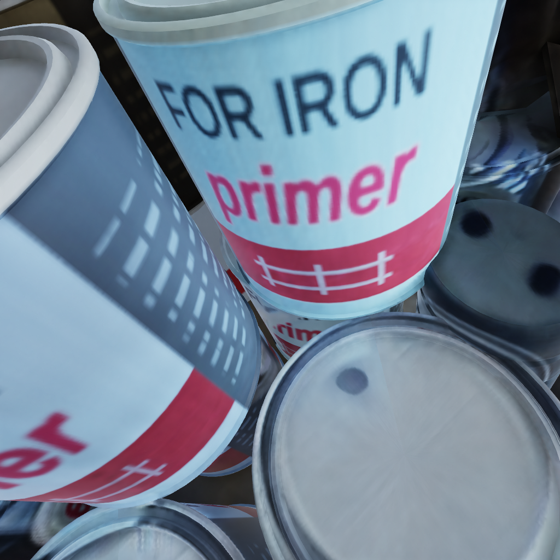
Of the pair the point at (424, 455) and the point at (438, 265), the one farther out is the point at (438, 265).
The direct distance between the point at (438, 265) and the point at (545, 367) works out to 49 mm.
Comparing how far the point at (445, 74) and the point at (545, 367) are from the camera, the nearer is the point at (445, 74).
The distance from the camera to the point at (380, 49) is 62 mm.
